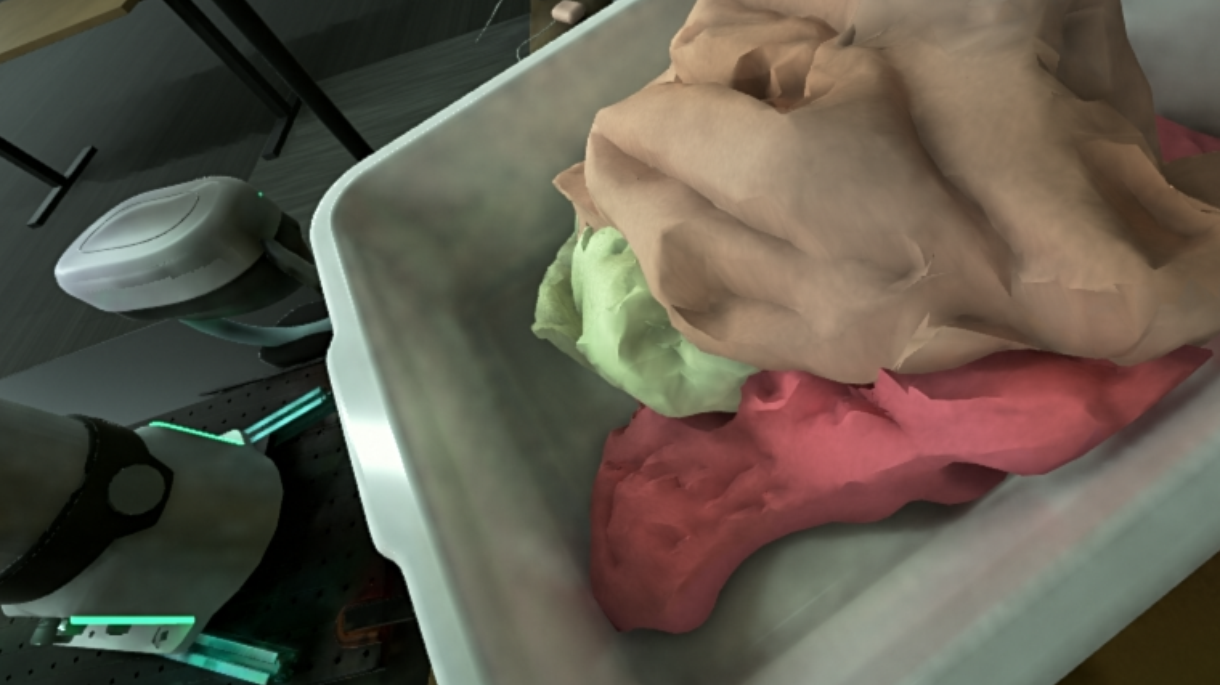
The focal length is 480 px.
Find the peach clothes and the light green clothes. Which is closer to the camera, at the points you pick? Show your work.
Peach clothes: pixel (927, 60), depth ≈ 12.0 cm
Light green clothes: pixel (622, 310), depth ≈ 16.5 cm
Depths: 12.0 < 16.5
Closer: peach clothes
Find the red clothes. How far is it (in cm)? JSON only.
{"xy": [795, 459], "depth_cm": 17.1}
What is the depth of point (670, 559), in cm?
17.0
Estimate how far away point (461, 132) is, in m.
0.224
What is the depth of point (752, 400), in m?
0.169
